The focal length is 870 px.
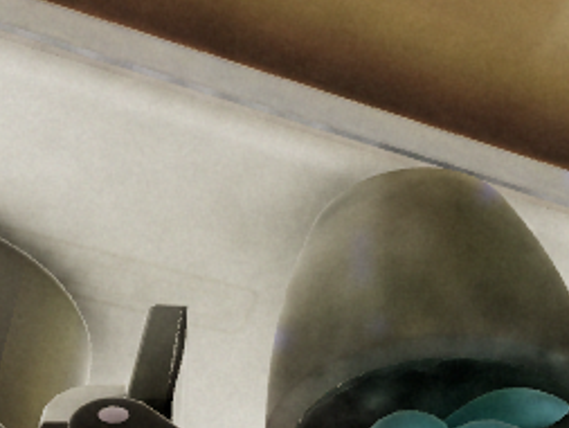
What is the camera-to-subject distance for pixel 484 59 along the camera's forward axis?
0.685ft

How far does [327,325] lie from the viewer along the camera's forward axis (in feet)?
0.476

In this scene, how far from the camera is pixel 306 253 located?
170 mm

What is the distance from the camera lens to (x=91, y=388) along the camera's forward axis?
129 millimetres

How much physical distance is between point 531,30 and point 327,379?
0.105 m

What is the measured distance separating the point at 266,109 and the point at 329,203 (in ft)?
0.076

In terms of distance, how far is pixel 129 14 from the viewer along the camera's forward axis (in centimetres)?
20.0

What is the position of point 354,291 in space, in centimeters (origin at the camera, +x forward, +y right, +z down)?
(14.7, 1.2, 1.3)

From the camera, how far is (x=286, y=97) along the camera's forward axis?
18.3 centimetres

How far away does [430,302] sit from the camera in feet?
0.456

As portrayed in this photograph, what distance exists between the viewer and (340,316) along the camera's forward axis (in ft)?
0.473

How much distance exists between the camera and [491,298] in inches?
5.52

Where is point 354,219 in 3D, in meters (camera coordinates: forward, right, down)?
(0.164, 0.013, 0.001)

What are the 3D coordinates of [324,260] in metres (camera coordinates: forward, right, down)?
(0.160, 0.007, 0.009)
